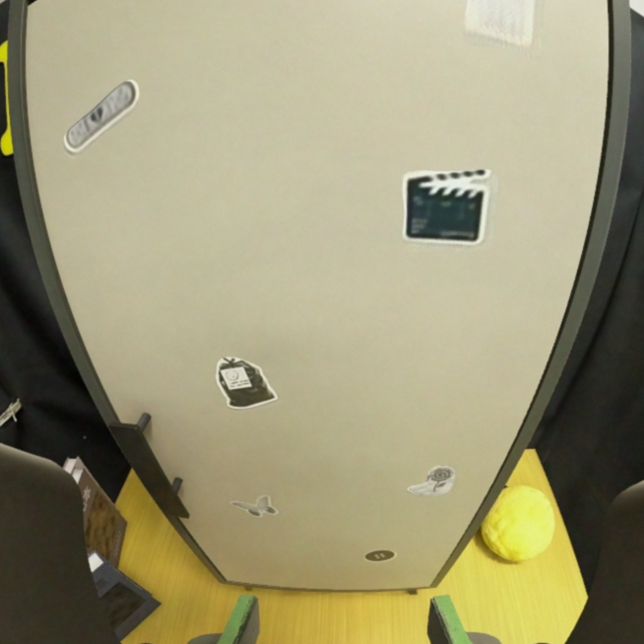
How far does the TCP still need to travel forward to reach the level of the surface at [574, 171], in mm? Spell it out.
eight millimetres
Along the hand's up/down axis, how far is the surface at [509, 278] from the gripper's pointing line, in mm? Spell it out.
one hundred sixty-eight millimetres up
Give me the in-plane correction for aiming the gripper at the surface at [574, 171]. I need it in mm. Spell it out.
one hundred thirty-six millimetres right, then two hundred twenty-six millimetres up
